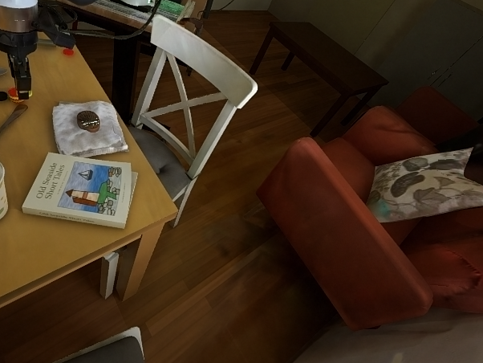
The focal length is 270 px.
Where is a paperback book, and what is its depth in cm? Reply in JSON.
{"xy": [91, 201], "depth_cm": 56.3}
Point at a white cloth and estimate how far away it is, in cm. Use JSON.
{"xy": [114, 137], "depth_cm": 68.8}
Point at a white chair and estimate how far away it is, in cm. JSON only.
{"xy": [167, 40], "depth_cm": 92.2}
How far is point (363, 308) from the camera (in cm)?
97.4
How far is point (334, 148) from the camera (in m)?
1.48
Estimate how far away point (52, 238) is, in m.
0.52
